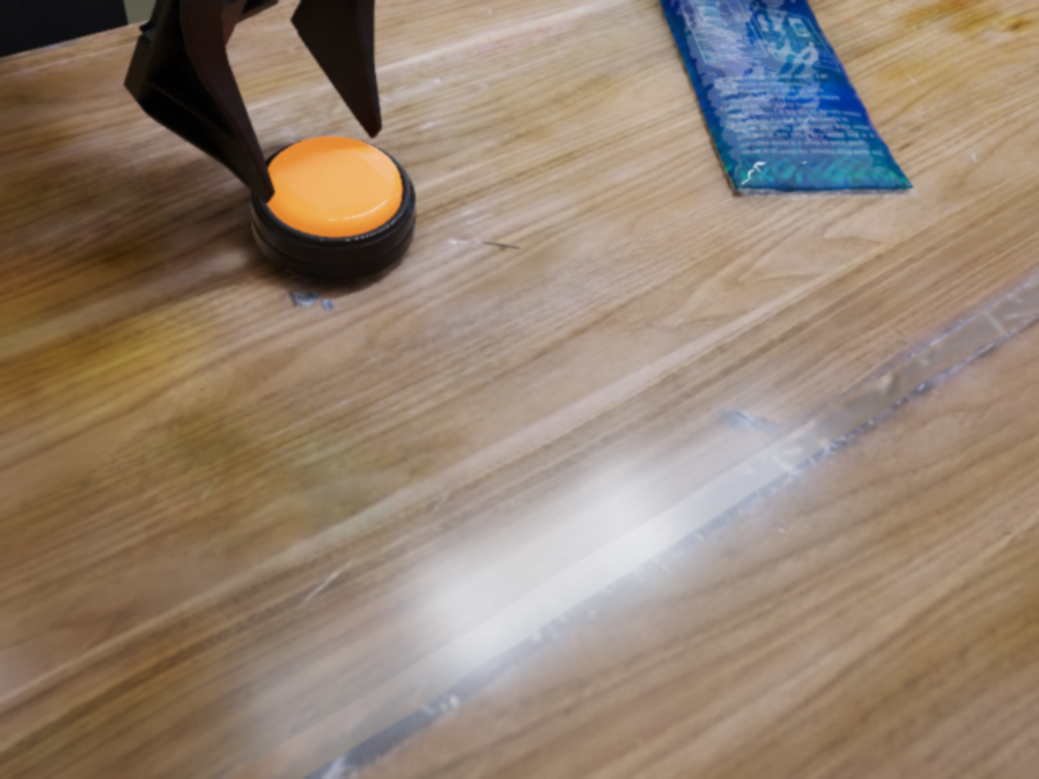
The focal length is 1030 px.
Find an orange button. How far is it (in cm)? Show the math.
Location: (349, 190)
Edge pixels: (250, 208), (415, 208)
Apparent size = 415 - 250 = 165 px
Real size ≈ 8.7 cm
Depth = focal length · real size / apparent size = 1030 · 8.7 / 165 = 54.3 cm
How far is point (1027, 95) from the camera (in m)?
0.742
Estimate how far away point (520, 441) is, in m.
0.507
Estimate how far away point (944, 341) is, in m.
0.584
